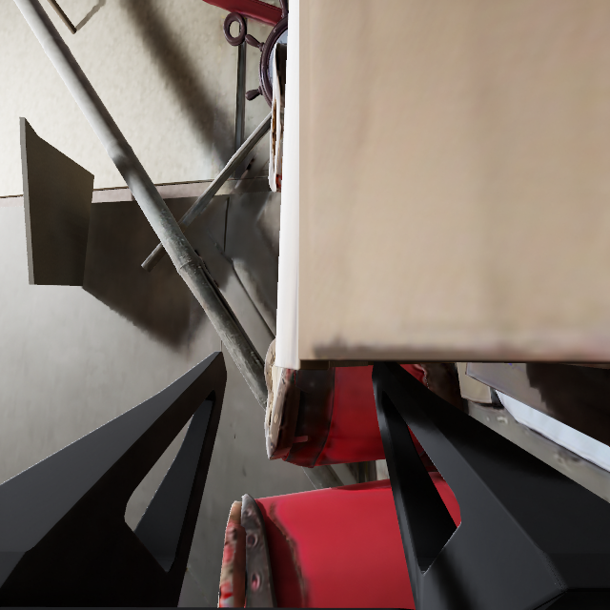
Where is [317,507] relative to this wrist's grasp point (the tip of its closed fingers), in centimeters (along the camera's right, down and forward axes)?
(1.6, 19.0, 18.1)

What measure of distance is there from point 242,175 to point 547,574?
3.165 ft

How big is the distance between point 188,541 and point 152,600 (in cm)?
1.8

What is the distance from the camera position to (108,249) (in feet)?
2.711

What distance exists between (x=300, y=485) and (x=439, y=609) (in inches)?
28.73

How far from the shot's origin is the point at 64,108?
991 mm

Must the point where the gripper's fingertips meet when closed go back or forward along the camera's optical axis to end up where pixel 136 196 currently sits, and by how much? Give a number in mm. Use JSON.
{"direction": "forward", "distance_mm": 568}

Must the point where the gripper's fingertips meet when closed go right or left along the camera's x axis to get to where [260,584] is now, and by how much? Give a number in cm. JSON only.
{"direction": "left", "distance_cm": 3.4}

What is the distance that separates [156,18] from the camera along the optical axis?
38.21 inches

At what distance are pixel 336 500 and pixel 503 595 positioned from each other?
31.0cm

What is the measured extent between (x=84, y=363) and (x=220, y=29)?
1.143 m

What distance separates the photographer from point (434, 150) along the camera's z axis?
37 millimetres

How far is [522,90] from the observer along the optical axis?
0.030m

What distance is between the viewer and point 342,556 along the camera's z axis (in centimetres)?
25.6

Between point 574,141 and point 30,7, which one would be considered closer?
point 574,141

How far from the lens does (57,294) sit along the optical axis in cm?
82.9

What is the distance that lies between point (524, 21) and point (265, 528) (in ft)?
1.133

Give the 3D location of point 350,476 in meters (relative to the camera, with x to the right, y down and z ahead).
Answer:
(0.110, 0.415, 0.677)

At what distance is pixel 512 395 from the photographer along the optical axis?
7.41 inches

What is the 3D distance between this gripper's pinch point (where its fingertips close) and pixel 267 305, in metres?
0.645

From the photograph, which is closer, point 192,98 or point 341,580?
point 341,580

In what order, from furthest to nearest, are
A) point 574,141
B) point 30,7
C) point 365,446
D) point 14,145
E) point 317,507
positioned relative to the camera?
point 14,145 → point 30,7 → point 365,446 → point 317,507 → point 574,141

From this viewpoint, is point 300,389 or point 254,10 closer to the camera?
point 300,389

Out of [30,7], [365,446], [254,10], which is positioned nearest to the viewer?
[365,446]

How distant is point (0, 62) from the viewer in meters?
1.064

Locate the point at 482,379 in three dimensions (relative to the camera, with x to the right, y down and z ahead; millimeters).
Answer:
(136, 57, 213)

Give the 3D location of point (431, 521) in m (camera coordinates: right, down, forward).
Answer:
(0.036, 0.062, 0.080)
